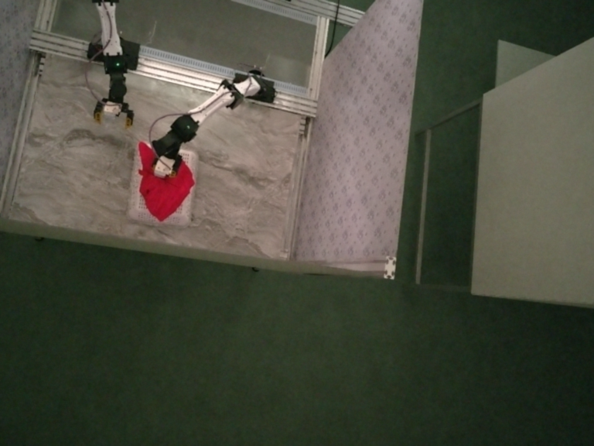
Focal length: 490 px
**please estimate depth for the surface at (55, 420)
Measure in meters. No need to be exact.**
2.6 meters.

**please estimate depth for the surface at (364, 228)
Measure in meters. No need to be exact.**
1.6 meters.

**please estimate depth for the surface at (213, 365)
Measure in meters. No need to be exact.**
2.8 meters.

